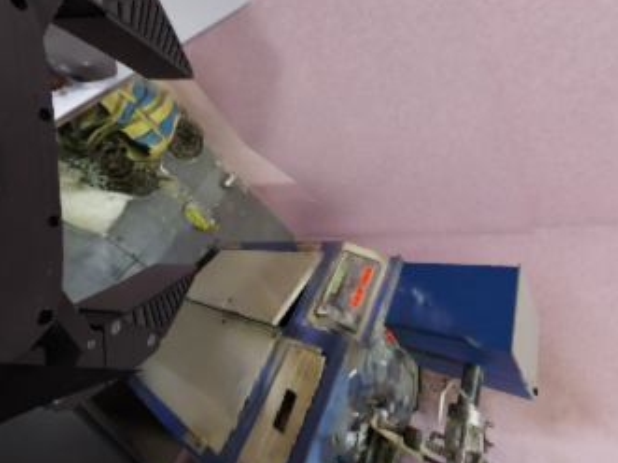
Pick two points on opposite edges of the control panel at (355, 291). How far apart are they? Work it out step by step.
Physical size ≈ 11.6 cm
Opposite edges: (327, 279), (375, 299)
Size in pixels = √((375 − 327)² + (299 − 279)²) = 52 px
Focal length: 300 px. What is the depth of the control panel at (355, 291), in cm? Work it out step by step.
Depth = focal length × physical size / size in pixels = 300 × 11.6 / 52 = 66.9 cm
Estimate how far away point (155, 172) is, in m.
1.076
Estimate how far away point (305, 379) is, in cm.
55.5
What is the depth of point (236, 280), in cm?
89.3
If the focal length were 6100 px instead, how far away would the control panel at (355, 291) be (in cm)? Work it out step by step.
Depth = focal length × physical size / size in pixels = 6100 × 11.6 / 52 = 1360.8 cm
